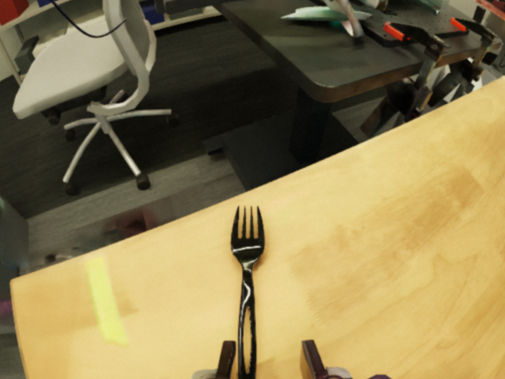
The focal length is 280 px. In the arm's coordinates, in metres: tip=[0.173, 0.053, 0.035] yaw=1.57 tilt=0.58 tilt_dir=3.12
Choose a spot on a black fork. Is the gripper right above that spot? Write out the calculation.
Black fork: at (242, 249)
Spot straight below the gripper: (264, 349)
Offset right in the image ≈ -0.018 m
Offset up in the image ≈ 0.083 m
Image right, in the arm's axes = (cos(yaw), sin(yaw)) = (cos(1.57), sin(1.57)) = (0.001, 1.000)
Image up, in the arm's axes = (-sin(yaw), cos(yaw)) = (-1.000, 0.001)
Move = offset right · image right + offset up · image up = -0.018 · (0.001, 1.000) + 0.083 · (-1.000, 0.001) = (-0.083, -0.018) m
New position = tip + move = (0.173, 0.053) + (-0.083, -0.018) = (0.090, 0.035) m
Length of the move = √((-0.083)² + (-0.018)²) = 0.085 m
Lined up (within 0.02 m)? 0.085 ≥ 0.02, so no
